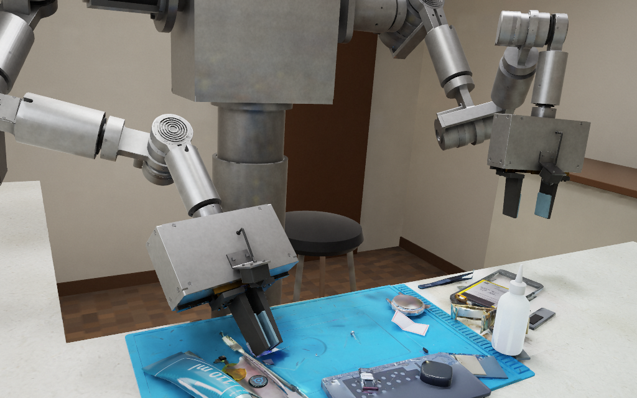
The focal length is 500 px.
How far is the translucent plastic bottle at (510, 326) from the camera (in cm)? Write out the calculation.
Physical size ≈ 7.2 cm
Opposite edges: (505, 354), (516, 294)
Size in the image = √((516 − 505)² + (354 − 294)²) = 61 px
Distance = focal length × physical size ÷ size in the image = 500 × 7.2 ÷ 61 = 59.0 cm
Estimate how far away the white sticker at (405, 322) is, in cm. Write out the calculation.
Physical size ≈ 4.4 cm
Opposite edges: (393, 316), (426, 332)
Size in the image = √((426 − 393)² + (332 − 316)²) = 37 px
Distance = focal length × physical size ÷ size in the image = 500 × 4.4 ÷ 37 = 59.5 cm
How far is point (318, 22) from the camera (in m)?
0.94
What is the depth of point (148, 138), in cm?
63.4
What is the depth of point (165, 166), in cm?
64.3
